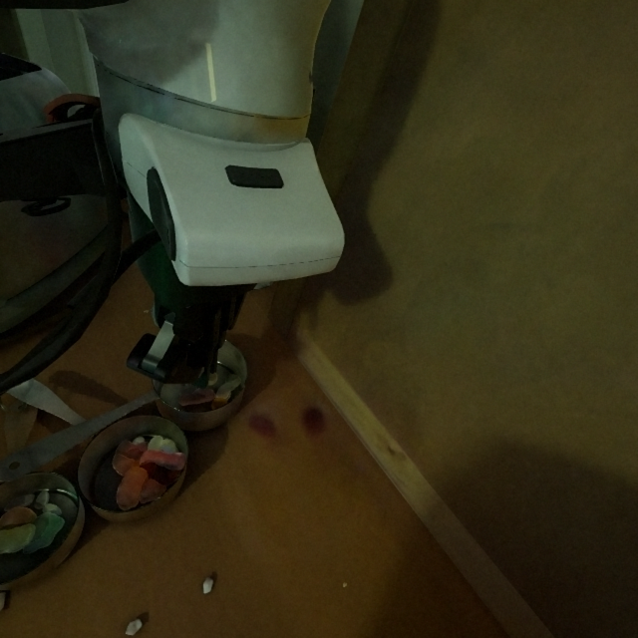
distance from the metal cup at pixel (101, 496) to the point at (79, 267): 0.25 m
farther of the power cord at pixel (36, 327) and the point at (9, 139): The power cord at pixel (36, 327)
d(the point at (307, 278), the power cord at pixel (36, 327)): 0.27 m
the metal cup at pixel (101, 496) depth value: 0.24 m
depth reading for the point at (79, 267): 0.36 m
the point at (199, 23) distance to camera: 0.10 m
